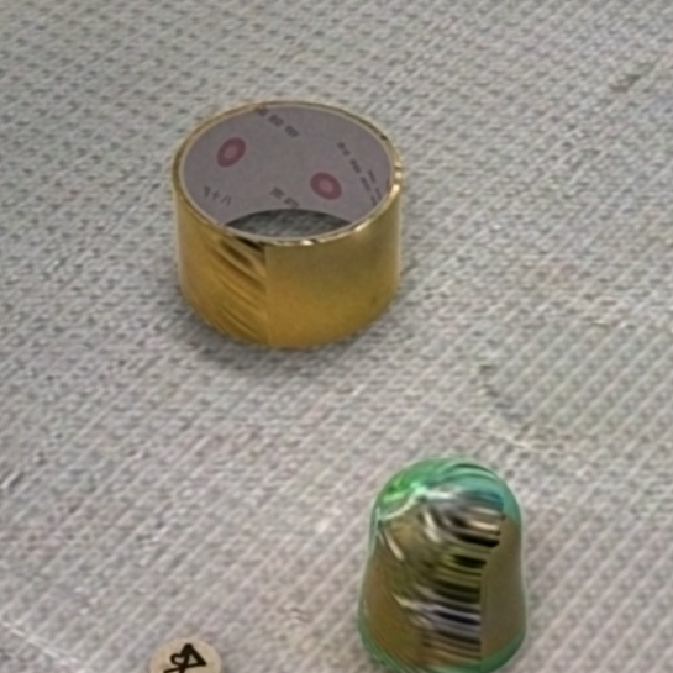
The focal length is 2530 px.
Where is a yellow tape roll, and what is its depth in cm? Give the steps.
Location: (280, 145)
Edges: (286, 100), (286, 346)
Apparent size = 346 - 100 = 246 px
Real size ≈ 10.0 cm
Distance = focal length * real size / apparent size = 2530 * 10.0 / 246 = 102.8 cm
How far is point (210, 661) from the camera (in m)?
0.842
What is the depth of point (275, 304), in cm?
94.6
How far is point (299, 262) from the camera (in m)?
0.931
